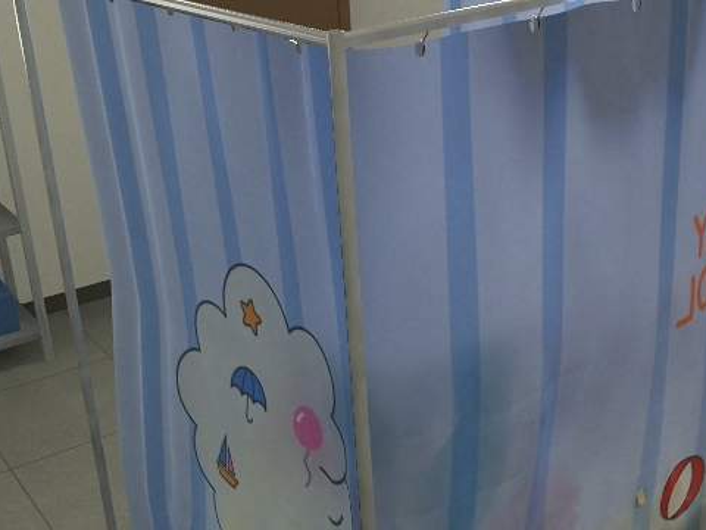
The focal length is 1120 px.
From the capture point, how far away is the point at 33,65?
2.226 meters

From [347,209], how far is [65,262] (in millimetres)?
1124

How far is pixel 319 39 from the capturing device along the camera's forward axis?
1.376 m

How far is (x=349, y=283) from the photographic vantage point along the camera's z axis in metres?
1.483

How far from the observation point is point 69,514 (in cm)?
371.9

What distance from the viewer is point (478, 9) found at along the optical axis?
1.479m

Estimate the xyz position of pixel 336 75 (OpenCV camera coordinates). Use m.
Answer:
(-0.021, -0.232, 1.373)

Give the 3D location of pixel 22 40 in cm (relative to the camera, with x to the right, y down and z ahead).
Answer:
(-64.3, -43.7, 220.4)

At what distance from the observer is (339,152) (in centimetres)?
141.2

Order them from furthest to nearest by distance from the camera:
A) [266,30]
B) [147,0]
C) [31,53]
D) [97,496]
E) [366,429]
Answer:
[97,496] → [31,53] → [147,0] → [366,429] → [266,30]

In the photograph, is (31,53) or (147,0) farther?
(31,53)

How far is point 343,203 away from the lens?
1.439 meters

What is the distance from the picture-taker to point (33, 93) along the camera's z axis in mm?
2245

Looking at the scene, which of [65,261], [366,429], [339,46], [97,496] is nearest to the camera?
[339,46]

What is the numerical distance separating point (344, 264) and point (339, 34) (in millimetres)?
303

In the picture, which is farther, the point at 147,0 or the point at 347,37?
the point at 147,0

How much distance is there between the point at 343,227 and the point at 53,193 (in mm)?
1068

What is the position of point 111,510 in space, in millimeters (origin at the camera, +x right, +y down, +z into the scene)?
(-566, 573, 2638)

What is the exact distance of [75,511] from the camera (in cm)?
373.2

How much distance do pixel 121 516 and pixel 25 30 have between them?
6.462 ft

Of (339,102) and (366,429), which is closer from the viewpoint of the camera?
(339,102)

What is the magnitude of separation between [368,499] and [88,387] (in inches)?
42.59
